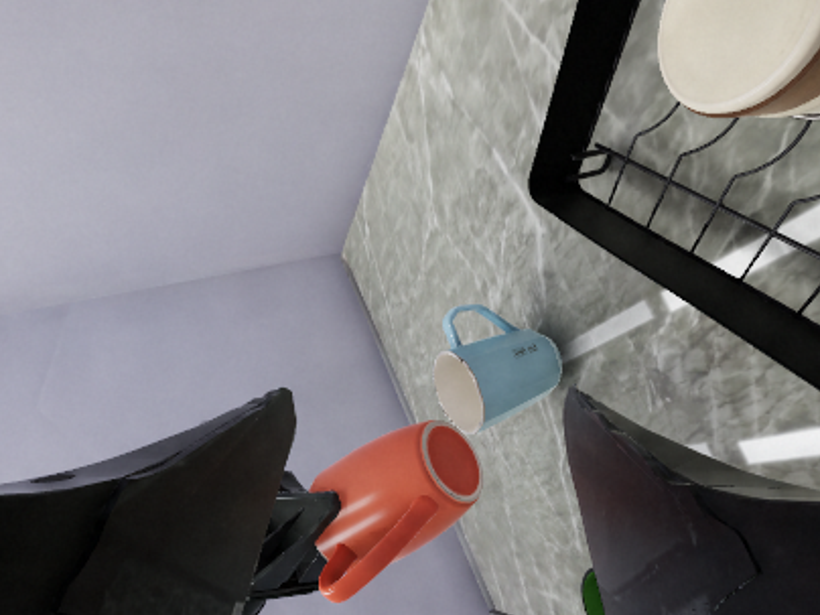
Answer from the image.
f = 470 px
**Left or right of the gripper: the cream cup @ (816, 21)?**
right

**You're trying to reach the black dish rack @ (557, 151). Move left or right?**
right

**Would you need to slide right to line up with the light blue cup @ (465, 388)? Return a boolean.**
True

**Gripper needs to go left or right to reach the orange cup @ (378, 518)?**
left

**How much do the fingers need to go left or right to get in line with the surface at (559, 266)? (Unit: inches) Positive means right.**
4.4

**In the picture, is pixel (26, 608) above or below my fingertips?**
Below

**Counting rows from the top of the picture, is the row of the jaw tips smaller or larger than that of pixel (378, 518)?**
Smaller

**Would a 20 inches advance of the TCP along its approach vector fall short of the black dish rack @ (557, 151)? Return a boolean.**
False

